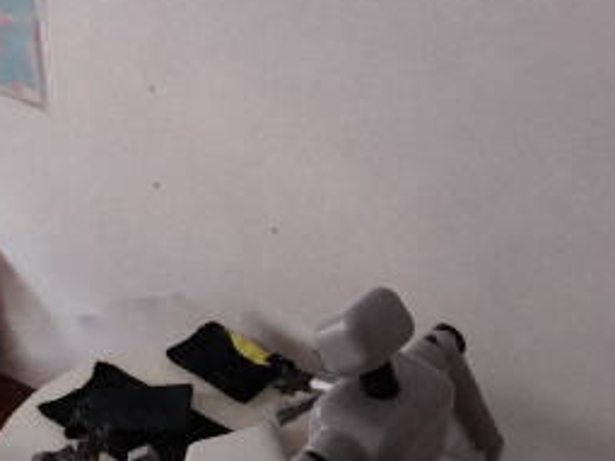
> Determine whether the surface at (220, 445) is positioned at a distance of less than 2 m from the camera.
No
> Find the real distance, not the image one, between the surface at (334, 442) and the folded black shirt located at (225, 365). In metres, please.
0.82 m
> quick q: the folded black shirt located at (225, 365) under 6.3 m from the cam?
Yes
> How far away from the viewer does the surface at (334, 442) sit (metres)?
2.08 m
